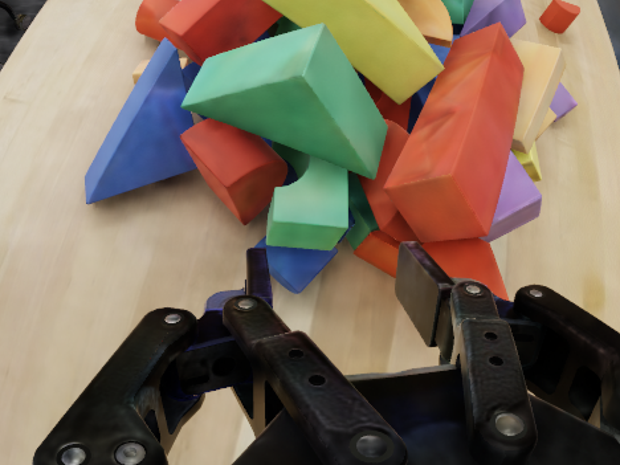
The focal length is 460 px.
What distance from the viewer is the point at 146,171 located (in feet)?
0.849

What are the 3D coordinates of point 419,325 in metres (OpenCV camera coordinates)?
(0.036, 0.030, 0.146)

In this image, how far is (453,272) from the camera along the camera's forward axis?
0.262 meters

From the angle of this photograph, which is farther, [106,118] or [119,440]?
[106,118]

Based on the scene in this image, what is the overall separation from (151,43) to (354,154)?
21.2 centimetres

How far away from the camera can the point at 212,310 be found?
12.2 cm

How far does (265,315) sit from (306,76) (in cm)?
10.8

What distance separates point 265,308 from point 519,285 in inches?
10.19

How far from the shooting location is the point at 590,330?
0.102 metres

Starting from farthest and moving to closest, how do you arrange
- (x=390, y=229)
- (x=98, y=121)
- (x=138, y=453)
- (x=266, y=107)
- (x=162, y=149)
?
(x=98, y=121), (x=162, y=149), (x=390, y=229), (x=266, y=107), (x=138, y=453)

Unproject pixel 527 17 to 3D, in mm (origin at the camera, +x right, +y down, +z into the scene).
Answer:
(240, -229, 426)

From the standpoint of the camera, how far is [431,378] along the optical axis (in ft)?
0.302

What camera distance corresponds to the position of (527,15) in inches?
16.85

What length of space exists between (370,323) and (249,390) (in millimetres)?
175

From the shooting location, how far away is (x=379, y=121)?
0.772 feet

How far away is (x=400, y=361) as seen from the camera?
27.8 cm

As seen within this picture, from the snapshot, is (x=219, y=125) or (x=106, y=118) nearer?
(x=219, y=125)
